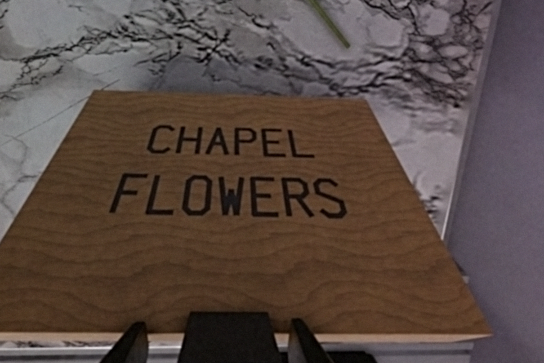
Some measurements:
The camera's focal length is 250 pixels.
Input: Is it the wooden box at (142,183) or point (48,178) that's closer to the gripper fingers?
Output: wooden box at (142,183)
Input: Give me the in-plane correction for aiming the gripper at point (42,188). I need it in cm.
Output: left 8.9, up 2.9
